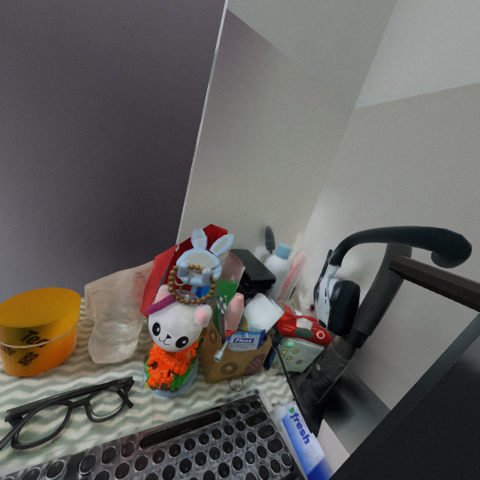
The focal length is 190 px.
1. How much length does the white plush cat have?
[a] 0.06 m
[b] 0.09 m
[b] 0.09 m
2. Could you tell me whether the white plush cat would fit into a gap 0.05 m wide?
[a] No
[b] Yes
[a] No
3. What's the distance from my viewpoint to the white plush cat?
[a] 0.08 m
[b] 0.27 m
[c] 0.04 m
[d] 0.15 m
[b] 0.27 m
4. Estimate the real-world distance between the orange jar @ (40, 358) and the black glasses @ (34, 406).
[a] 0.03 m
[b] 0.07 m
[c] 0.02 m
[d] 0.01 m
[b] 0.07 m
